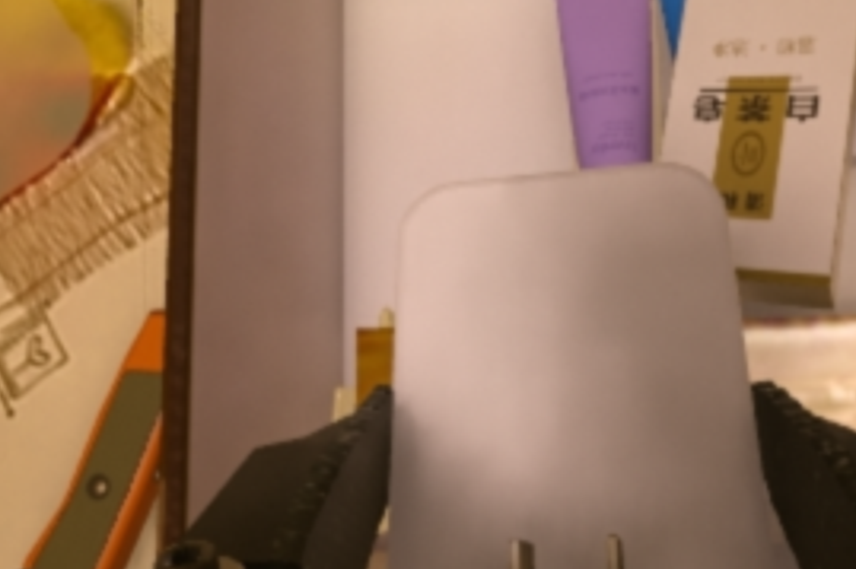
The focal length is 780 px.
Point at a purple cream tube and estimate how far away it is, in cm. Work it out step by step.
Pixel: (609, 131)
Opposite edges: (563, 57), (651, 50)
Apparent size = √((651 - 563)² + (57 - 50)²) = 88 px
True size ≈ 3.1 cm
Depth = focal length · true size / apparent size = 780 · 3.1 / 88 = 27.5 cm
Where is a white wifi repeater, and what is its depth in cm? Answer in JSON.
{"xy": [555, 484], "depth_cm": 11.5}
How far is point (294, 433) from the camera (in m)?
0.263
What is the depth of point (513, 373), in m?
0.122
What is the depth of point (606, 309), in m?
0.123
